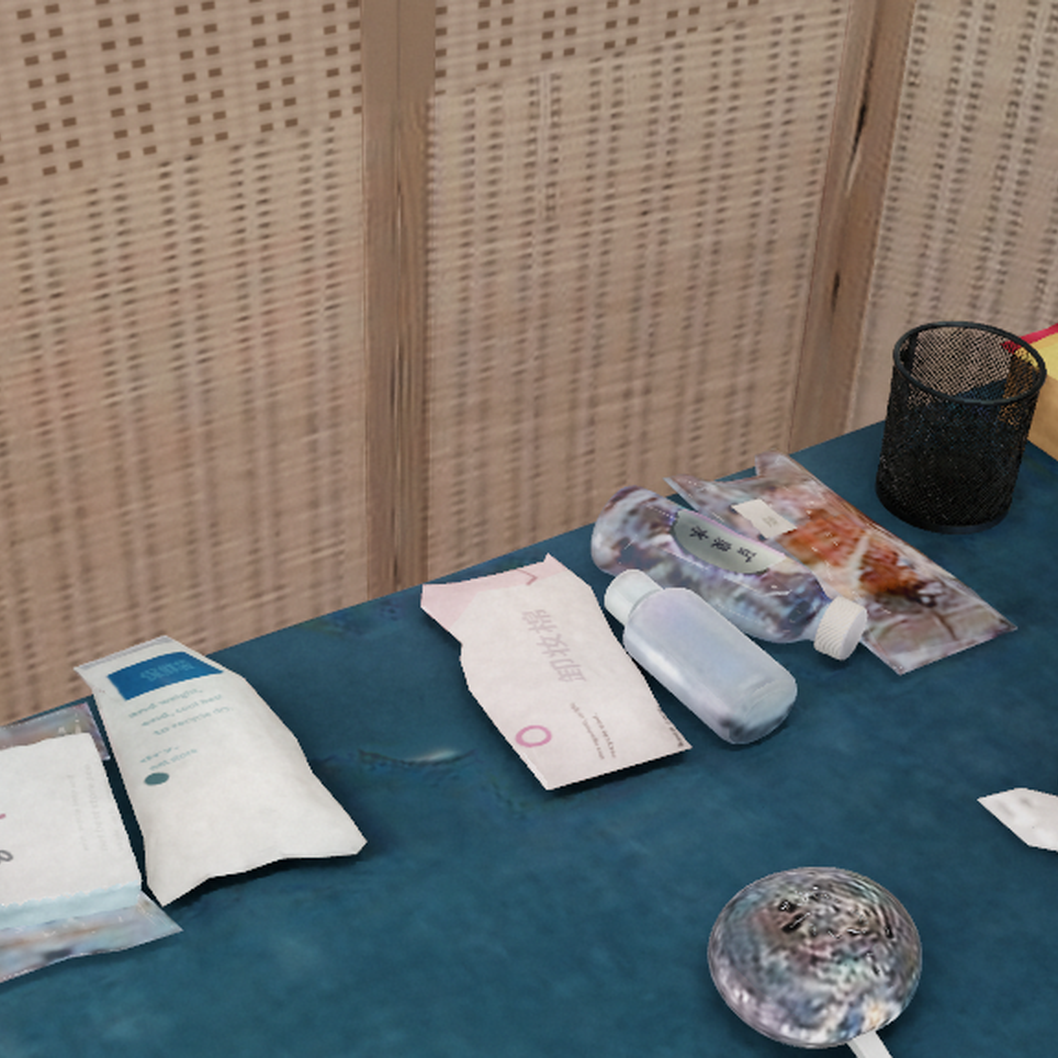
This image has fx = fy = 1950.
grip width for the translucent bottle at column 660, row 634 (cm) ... 5
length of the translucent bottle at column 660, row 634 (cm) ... 10
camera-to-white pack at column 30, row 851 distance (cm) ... 92
